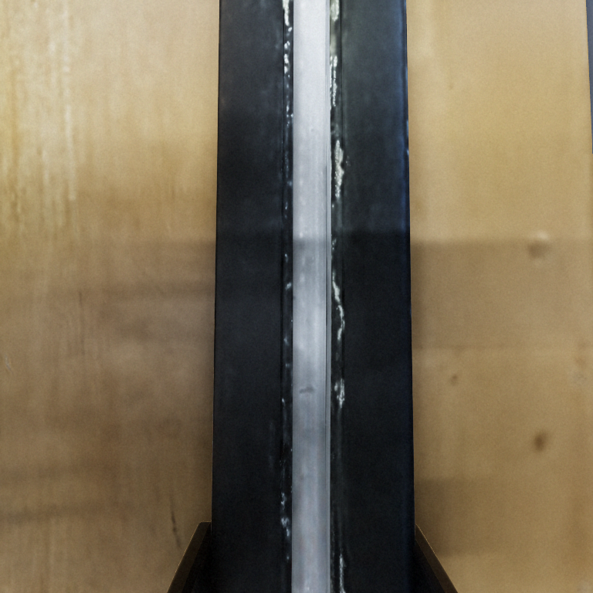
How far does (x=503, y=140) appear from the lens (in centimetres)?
12.0

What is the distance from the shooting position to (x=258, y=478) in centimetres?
9.4

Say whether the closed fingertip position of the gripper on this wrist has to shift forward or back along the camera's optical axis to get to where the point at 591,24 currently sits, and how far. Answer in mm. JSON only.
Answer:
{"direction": "forward", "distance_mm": 171}

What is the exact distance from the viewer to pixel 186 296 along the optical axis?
117 mm

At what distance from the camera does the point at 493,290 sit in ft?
0.39

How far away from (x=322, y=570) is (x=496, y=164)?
17.5 cm

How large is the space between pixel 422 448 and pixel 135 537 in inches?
4.82

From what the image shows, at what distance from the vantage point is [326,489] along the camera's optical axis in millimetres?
105

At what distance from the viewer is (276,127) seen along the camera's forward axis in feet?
0.33

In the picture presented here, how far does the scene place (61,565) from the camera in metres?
0.11

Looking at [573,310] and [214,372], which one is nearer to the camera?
[214,372]

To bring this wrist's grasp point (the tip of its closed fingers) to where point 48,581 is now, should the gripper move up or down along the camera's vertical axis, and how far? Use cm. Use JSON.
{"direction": "down", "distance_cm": 2.2}

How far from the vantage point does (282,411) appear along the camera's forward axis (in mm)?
96

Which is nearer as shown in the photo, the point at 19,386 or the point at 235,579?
the point at 235,579

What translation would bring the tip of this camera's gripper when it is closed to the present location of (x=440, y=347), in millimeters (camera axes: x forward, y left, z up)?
(8, -55, 71)

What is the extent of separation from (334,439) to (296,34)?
15.6cm

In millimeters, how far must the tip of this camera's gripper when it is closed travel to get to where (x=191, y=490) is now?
50

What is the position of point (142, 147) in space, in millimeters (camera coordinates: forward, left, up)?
(118, 65, 63)

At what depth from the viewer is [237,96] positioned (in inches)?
3.98

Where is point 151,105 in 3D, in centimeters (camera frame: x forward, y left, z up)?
(11.9, 6.1, 8.1)

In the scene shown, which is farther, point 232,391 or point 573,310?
point 573,310

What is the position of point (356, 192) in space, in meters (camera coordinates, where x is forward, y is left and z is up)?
(0.098, -0.021, 0.036)

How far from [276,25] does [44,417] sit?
0.580ft

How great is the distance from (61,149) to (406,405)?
0.554 ft

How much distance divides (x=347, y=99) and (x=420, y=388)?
4.50 inches
